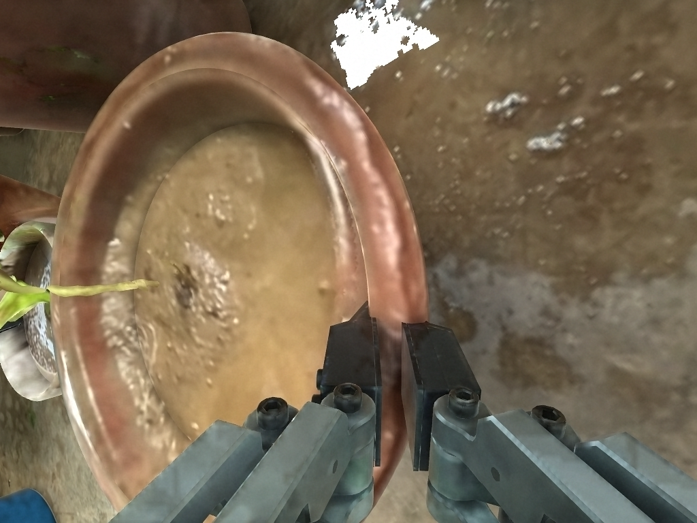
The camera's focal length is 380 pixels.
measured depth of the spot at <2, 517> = 51.0 centimetres
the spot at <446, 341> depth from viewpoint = 9.3 centimetres
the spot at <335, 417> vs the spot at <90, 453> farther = the spot at <90, 453>
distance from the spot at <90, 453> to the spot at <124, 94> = 17.5 centimetres
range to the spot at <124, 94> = 17.5 centimetres
